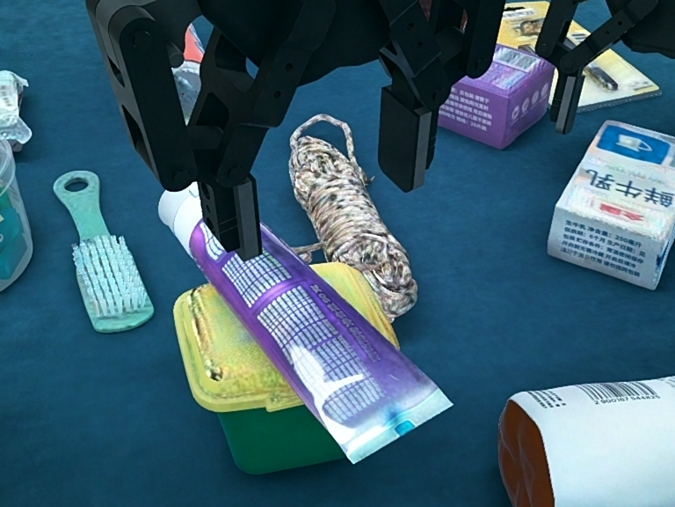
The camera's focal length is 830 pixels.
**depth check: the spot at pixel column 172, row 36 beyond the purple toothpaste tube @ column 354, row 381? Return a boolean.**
false

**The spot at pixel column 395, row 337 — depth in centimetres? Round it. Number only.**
36

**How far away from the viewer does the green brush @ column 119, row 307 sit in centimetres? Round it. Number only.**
47

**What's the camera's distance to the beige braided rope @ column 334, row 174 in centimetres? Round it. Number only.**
52

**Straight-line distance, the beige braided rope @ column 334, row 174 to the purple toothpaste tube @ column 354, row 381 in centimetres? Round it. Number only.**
22

